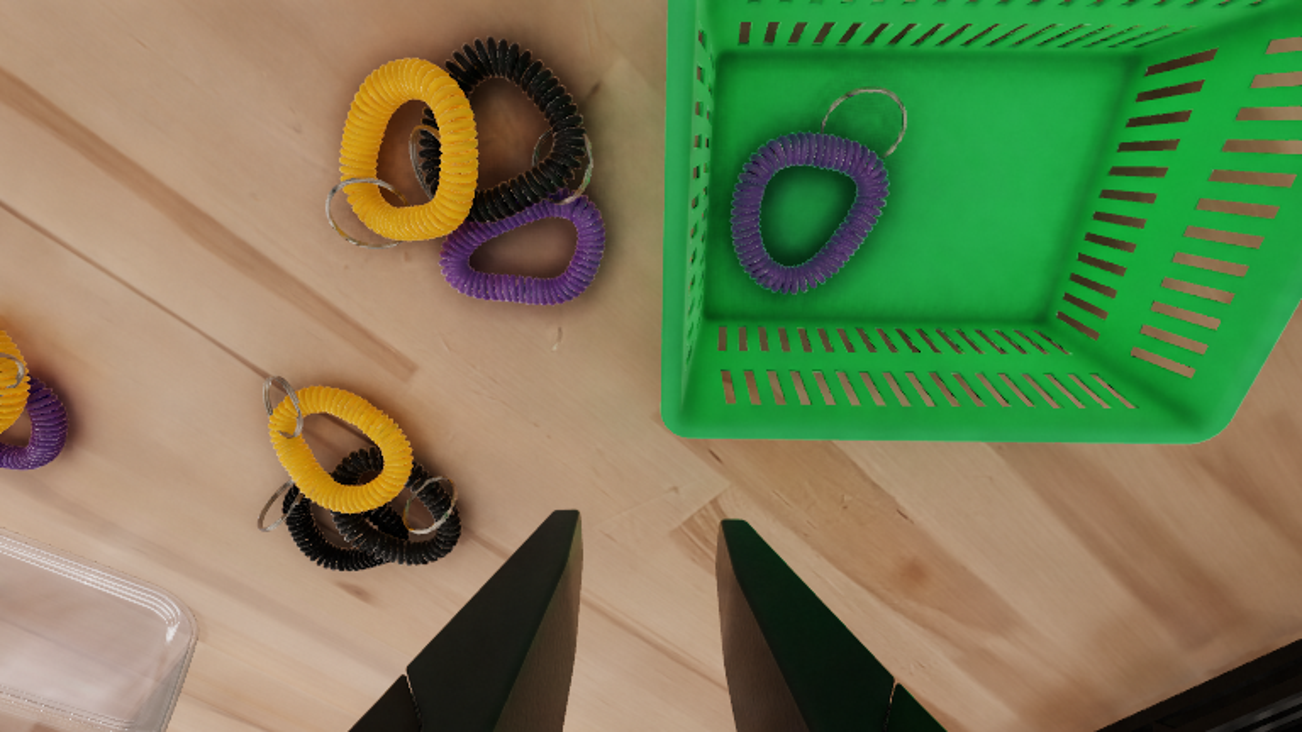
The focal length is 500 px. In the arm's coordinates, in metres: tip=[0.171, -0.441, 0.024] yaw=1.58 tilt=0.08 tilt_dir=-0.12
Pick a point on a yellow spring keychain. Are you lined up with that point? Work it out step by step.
Yellow spring keychain: pixel (453, 204)
Going straight down, the gripper lands at: (653, 313)
Gap right in the image: about -0.059 m
Gap up in the image: about 0.043 m
Image right, in the arm's axes = (cos(yaw), sin(yaw)) = (cos(1.58), sin(1.58)) = (-0.009, 1.000)
Image up, in the arm's axes = (-sin(yaw), cos(yaw)) = (-1.000, -0.009)
Move = gap right * image right + gap up * image up = -0.059 * (-0.009, 1.000) + 0.043 * (-1.000, -0.009) = (-0.042, -0.059) m
New position = tip + move = (0.171, -0.441) + (-0.042, -0.059) = (0.129, -0.500) m
Length of the move = sqrt((-0.042)^2 + (-0.059)^2) = 0.072 m
Lined up (within 0.02 m)? 0.072 >= 0.02, so no
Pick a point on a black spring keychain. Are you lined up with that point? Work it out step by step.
Black spring keychain: pixel (443, 507)
Going straight down, the gripper lands at: (653, 313)
Gap right in the image: about -0.090 m
Gap up in the image: about -0.085 m
Image right, in the arm's axes = (cos(yaw), sin(yaw)) = (cos(1.58), sin(1.58)) = (-0.009, 1.000)
Image up, in the arm's axes = (-sin(yaw), cos(yaw)) = (-1.000, -0.009)
Move = gap right * image right + gap up * image up = -0.090 * (-0.009, 1.000) + (-0.085) * (-1.000, -0.009) = (0.086, -0.089) m
New position = tip + move = (0.171, -0.441) + (0.086, -0.089) = (0.257, -0.530) m
Length of the move = sqrt(0.086^2 + (-0.089)^2) = 0.124 m
Lined up (within 0.02 m)? 0.124 >= 0.02, so no
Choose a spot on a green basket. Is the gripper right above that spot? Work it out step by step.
Green basket: pixel (987, 224)
Going straight down, the gripper lands at: (653, 313)
Gap right in the image: about 0.113 m
Gap up in the image: about 0.034 m
Image right, in the arm's axes = (cos(yaw), sin(yaw)) = (cos(1.58), sin(1.58)) = (-0.009, 1.000)
Image up, in the arm's axes = (-sin(yaw), cos(yaw)) = (-1.000, -0.009)
Move = gap right * image right + gap up * image up = 0.113 * (-0.009, 1.000) + 0.034 * (-1.000, -0.009) = (-0.035, 0.113) m
New position = tip + move = (0.171, -0.441) + (-0.035, 0.113) = (0.136, -0.328) m
Length of the move = sqrt((-0.035)^2 + 0.113^2) = 0.118 m
Lined up (within 0.02 m)? 0.118 >= 0.02, so no
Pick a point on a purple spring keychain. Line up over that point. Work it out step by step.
Purple spring keychain: pixel (856, 166)
Going straight down, the gripper lands at: (653, 313)
Gap right in the image: about 0.062 m
Gap up in the image: about 0.052 m
Image right, in the arm's axes = (cos(yaw), sin(yaw)) = (cos(1.58), sin(1.58)) = (-0.009, 1.000)
Image up, in the arm's axes = (-sin(yaw), cos(yaw)) = (-1.000, -0.009)
Move = gap right * image right + gap up * image up = 0.062 * (-0.009, 1.000) + 0.052 * (-1.000, -0.009) = (-0.053, 0.062) m
New position = tip + move = (0.171, -0.441) + (-0.053, 0.062) = (0.118, -0.379) m
Length of the move = sqrt((-0.053)^2 + 0.062^2) = 0.082 m
Already lined up (within 0.02 m)? 0.082 >= 0.02, so no
